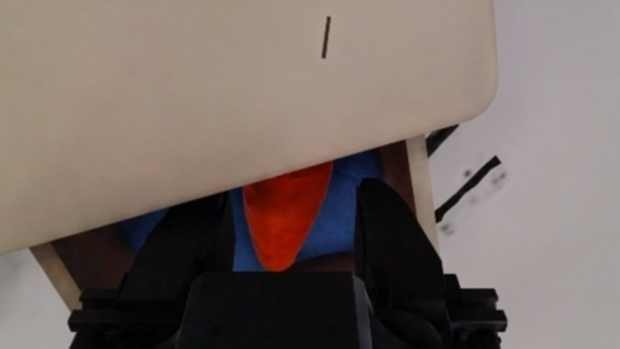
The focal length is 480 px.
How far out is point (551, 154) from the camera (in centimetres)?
27.1

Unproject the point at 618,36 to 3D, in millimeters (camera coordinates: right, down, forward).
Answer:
(162, -72, 252)

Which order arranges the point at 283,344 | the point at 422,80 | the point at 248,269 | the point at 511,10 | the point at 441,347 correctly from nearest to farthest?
1. the point at 283,344
2. the point at 441,347
3. the point at 422,80
4. the point at 248,269
5. the point at 511,10

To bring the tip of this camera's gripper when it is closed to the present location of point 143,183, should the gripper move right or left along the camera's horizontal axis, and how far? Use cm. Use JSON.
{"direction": "left", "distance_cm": 3.5}

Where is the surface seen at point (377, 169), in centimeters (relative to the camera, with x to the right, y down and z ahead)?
(2.5, -0.2, 17.5)

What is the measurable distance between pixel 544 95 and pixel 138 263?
229 mm

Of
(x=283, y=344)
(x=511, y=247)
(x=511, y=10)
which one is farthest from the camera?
(x=511, y=247)

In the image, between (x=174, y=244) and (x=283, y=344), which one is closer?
(x=283, y=344)

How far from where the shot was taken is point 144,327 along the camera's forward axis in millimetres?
103

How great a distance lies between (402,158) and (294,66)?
0.05 meters

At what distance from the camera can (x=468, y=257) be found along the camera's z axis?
0.937 ft

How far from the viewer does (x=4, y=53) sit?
0.10m

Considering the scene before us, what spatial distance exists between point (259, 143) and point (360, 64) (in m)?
0.03

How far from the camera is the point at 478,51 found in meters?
0.12

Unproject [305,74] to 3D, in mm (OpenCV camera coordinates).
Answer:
(-1, -23, 113)

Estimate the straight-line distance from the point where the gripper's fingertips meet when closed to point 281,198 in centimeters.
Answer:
1.0

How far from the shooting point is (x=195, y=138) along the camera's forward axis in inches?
4.45

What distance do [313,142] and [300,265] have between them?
0.320 feet

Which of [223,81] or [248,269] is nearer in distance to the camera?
[223,81]

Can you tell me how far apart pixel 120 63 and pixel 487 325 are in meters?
0.10

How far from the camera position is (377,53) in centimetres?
11.4

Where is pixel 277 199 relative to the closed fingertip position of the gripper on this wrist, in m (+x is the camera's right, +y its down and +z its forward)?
(-0.005, -0.003, 0.008)

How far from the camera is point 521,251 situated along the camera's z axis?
0.959 feet

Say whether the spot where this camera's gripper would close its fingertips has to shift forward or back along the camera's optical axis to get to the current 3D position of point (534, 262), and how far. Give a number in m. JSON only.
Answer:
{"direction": "forward", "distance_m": 0.148}

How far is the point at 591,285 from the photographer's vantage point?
31.5 centimetres

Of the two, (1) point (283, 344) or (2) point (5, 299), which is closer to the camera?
(1) point (283, 344)

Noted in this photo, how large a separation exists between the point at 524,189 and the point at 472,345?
0.628 feet
